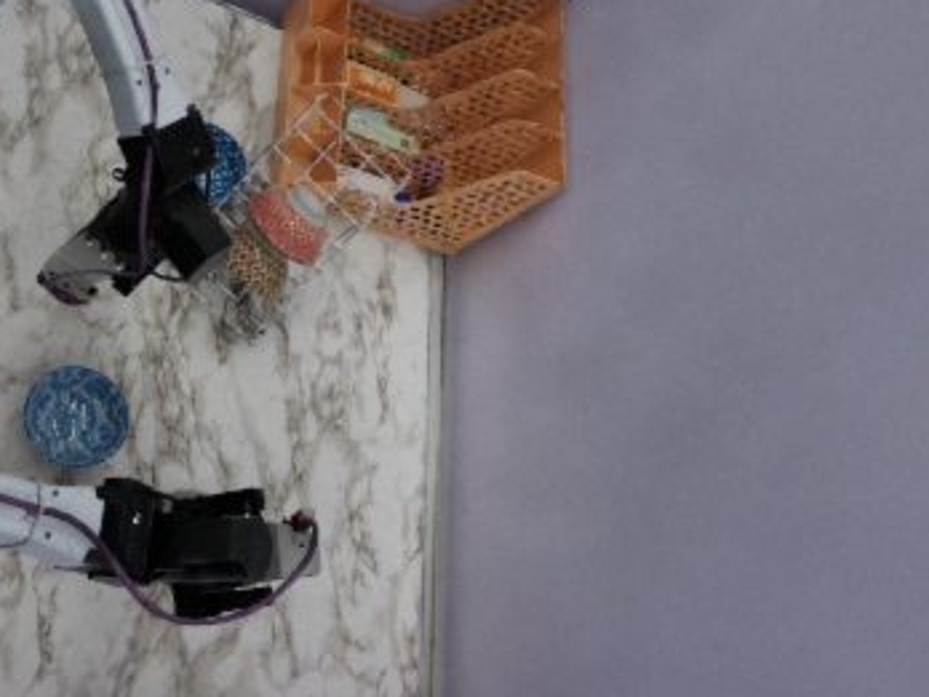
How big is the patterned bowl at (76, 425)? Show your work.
Real span: about 11.5 cm
Edges: (24, 416), (128, 416)
Apparent span = 128 - 24 = 104 px
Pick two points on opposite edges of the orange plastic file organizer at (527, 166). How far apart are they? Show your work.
Real span: about 41.4 cm
Edges: (275, 113), (563, 117)
Apparent span = sqrt((563 - 275)^2 + (117 - 113)^2) = 288 px
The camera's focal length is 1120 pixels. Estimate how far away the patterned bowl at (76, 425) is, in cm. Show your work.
Depth = focal length * real span / apparent span = 1120 * 11.5 / 104 = 123.8 cm
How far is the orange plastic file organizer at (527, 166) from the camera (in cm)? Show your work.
Depth = focal length * real span / apparent span = 1120 * 41.4 / 288 = 161.0 cm
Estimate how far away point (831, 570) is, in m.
1.067
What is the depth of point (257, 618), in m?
1.402
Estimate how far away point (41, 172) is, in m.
1.404
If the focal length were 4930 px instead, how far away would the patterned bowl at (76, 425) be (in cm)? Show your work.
Depth = focal length * real span / apparent span = 4930 * 11.5 / 104 = 545.1 cm
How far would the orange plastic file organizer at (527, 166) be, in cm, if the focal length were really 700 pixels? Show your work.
Depth = focal length * real span / apparent span = 700 * 41.4 / 288 = 100.6 cm
